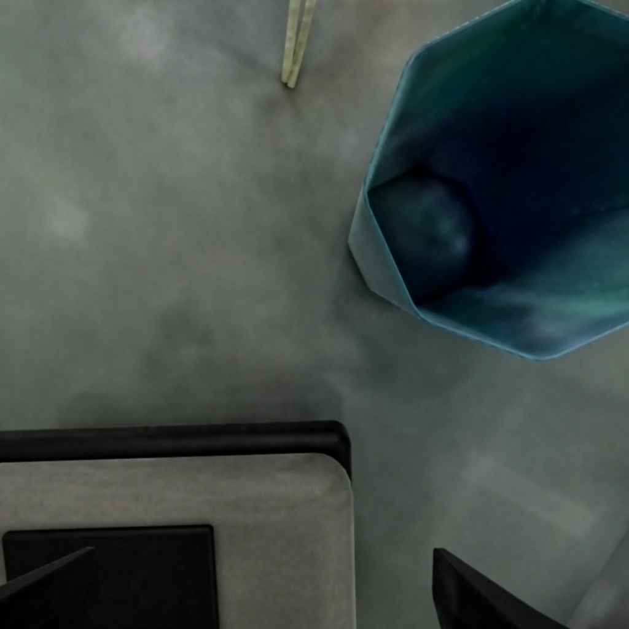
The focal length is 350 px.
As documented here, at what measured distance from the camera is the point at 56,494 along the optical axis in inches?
13.56

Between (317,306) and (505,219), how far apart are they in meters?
0.273

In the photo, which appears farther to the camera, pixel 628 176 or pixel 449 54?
pixel 628 176

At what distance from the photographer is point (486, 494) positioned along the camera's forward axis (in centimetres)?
54.6

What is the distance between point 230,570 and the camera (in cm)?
33.8

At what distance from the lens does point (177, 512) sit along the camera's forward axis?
0.335 metres

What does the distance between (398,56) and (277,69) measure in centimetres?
17.0

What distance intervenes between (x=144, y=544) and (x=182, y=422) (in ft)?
0.710

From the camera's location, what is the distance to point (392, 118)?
0.940 feet

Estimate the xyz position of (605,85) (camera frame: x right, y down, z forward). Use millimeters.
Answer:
(221, -174, 265)

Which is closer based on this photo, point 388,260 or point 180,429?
point 388,260

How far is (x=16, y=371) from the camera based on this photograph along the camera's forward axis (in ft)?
1.725

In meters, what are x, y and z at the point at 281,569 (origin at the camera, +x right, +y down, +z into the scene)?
(-0.032, 0.247, 0.338)

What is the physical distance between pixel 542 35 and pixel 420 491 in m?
0.560

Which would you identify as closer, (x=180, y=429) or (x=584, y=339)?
(x=584, y=339)

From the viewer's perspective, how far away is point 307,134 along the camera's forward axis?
1.627ft

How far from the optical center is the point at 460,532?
0.551m
